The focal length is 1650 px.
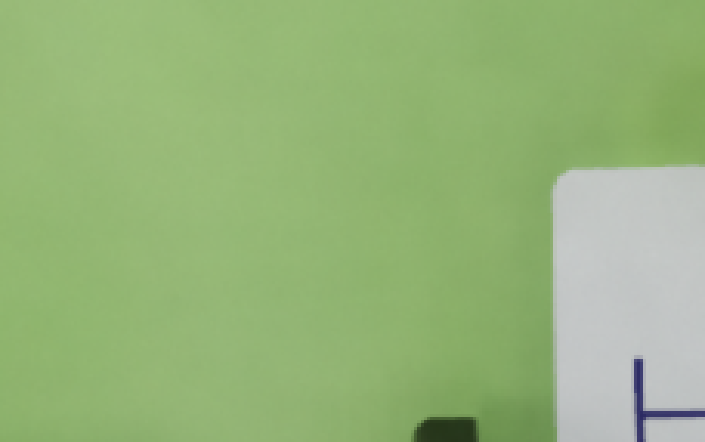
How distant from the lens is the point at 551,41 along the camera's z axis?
16.2 centimetres

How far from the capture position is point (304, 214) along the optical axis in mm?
169

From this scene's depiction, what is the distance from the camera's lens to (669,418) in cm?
16.8

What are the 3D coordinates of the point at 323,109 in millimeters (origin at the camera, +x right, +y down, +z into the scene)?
(-3, -11, 166)

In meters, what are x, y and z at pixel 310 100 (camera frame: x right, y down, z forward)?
(-0.004, -0.012, 0.166)

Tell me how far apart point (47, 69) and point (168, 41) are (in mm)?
13

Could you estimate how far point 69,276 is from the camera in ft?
0.57

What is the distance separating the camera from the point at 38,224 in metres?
0.17

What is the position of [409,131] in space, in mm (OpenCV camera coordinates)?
(6, -9, 166)

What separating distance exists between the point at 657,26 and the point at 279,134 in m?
0.04

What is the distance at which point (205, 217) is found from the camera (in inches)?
6.72

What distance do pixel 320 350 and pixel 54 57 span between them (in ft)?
0.13

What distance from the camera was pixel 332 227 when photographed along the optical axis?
0.17 m

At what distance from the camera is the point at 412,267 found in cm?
16.9

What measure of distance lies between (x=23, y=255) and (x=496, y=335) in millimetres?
50

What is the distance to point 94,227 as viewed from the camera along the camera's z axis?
0.566ft

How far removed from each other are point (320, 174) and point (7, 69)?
0.108 feet
